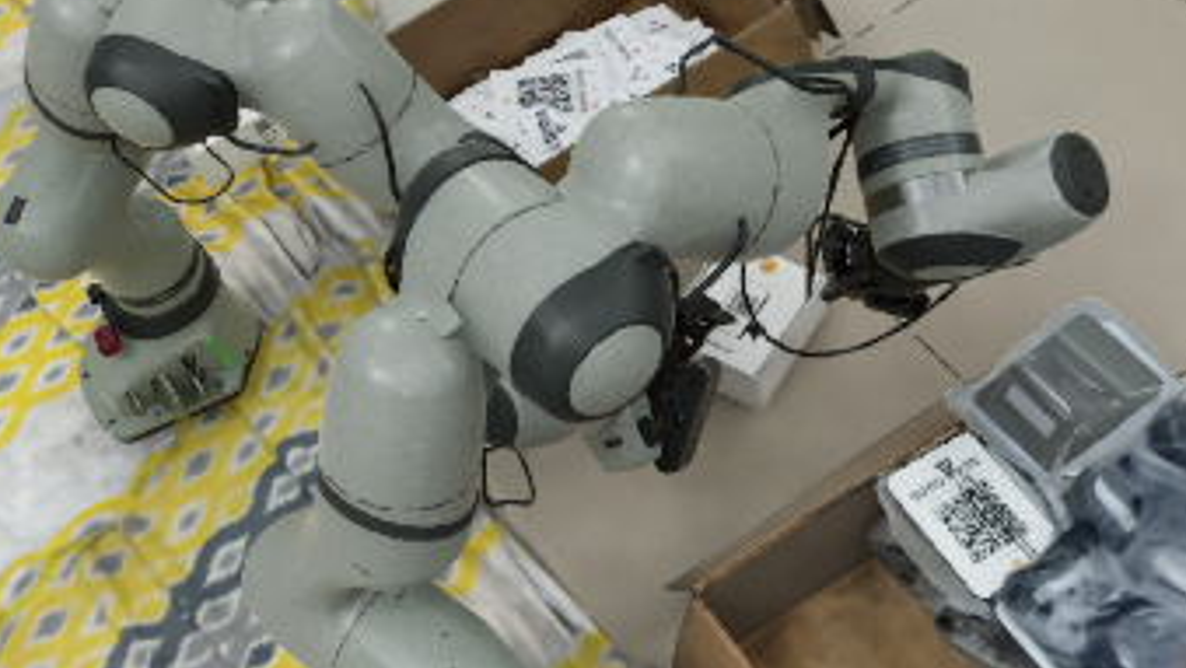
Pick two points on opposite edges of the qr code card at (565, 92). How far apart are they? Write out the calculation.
Physical span ≈ 14.7 cm
Endpoints: (493, 103), (608, 87)
Span in the image = √((608 − 493)² + (103 − 87)²) = 116 px
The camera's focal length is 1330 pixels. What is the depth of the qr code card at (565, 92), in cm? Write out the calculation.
Depth = focal length × physical span ÷ span in the image = 1330 × 14.7 ÷ 116 = 168.5 cm
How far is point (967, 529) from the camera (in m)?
1.184
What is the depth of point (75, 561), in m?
1.501
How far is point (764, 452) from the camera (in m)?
1.437
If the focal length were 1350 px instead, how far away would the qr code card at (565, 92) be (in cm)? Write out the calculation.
Depth = focal length × physical span ÷ span in the image = 1350 × 14.7 ÷ 116 = 171.1 cm
